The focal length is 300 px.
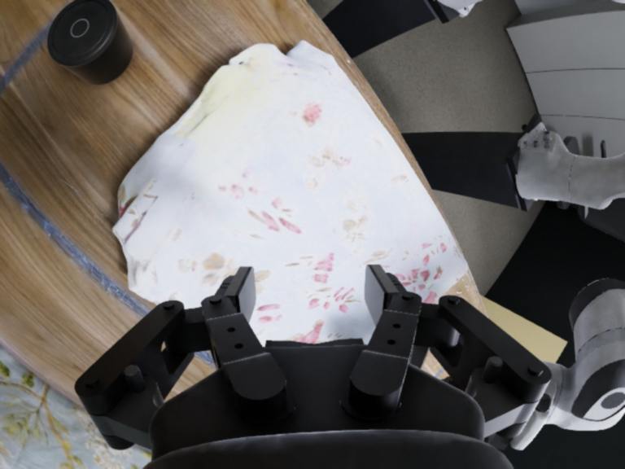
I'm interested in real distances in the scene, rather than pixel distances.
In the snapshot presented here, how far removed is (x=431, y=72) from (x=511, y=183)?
3.857 ft

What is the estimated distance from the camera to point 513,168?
1.864ft

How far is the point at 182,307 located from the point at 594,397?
39.3 cm

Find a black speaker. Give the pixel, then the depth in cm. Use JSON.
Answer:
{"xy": [76, 39], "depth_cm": 17.3}

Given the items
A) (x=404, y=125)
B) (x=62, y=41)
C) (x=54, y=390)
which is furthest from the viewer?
(x=404, y=125)

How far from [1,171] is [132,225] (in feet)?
0.800

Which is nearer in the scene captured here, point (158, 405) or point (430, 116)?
point (158, 405)

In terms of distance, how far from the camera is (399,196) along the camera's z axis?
1.284ft

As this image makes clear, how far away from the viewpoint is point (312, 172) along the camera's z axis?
0.336 m

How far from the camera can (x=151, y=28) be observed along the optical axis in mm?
273

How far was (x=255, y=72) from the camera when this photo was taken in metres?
0.288

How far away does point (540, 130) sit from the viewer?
57.5 centimetres

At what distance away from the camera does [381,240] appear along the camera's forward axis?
405mm

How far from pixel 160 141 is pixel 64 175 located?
0.154m

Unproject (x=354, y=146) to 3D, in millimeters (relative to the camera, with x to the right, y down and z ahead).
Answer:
(51, -107, 347)

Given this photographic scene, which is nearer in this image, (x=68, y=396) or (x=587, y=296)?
(x=587, y=296)

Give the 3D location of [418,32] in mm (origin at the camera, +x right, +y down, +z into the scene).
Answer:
(605, -1151, 1331)

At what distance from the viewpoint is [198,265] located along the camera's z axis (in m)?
0.329
